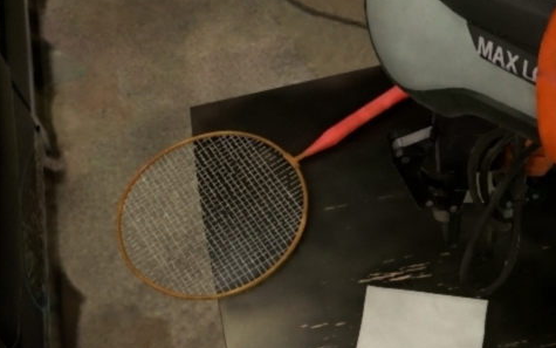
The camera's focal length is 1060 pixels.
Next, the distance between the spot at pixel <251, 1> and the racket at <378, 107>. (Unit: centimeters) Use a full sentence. Between the spot at pixel <251, 1> and the racket at <378, 107>, the distance is 80 centimeters.
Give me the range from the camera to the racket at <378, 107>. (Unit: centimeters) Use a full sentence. From the lens, the racket at <378, 107> is about 164 centimeters away.
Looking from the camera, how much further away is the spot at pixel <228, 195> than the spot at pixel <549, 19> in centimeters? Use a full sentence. The additional distance from the camera to the spot at pixel <228, 195>, beyond the spot at pixel <549, 19>, is 120 centimeters.
